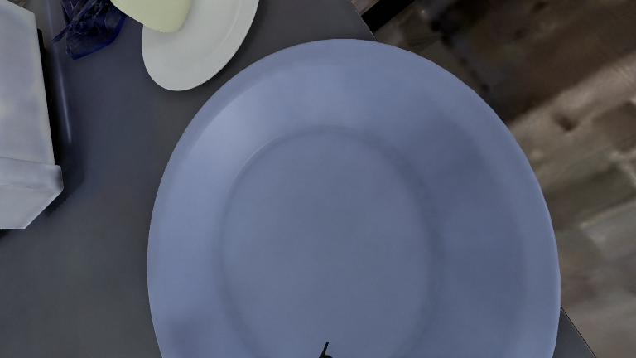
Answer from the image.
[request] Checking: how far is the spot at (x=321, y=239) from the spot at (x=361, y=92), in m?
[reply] 0.099 m
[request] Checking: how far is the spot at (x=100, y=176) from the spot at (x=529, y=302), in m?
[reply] 0.407 m
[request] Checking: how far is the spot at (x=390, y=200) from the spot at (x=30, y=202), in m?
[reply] 0.394 m
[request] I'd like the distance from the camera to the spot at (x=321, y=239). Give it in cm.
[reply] 20.7 cm
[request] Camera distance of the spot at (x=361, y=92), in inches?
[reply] 7.5 in
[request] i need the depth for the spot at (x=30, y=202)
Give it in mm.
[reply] 340 mm
